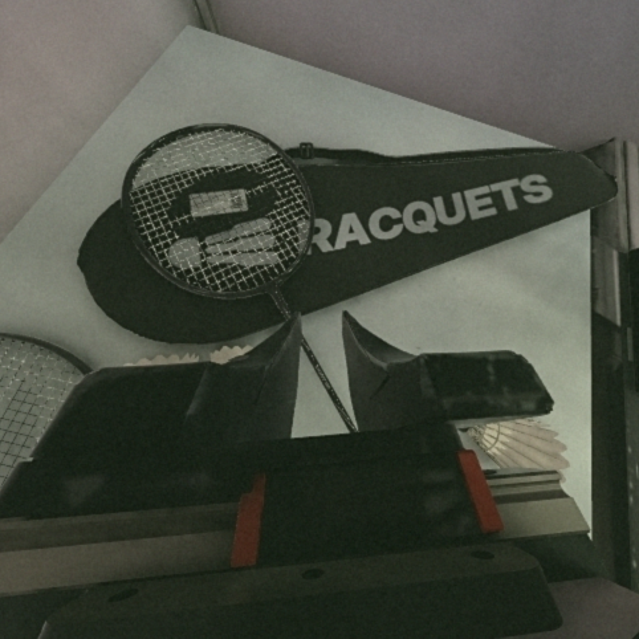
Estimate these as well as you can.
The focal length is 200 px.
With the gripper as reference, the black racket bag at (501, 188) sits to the right.
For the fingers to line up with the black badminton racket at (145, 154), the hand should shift 21.1 centimetres to the left.
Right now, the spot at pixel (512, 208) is 32.0 centimetres from the gripper tips.
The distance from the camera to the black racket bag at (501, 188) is 28.9 centimetres.
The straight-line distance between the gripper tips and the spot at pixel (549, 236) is 35.3 centimetres.
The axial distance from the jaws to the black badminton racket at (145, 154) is 22.3 centimetres.
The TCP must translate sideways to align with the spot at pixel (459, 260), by 18.0 centimetres to the right.
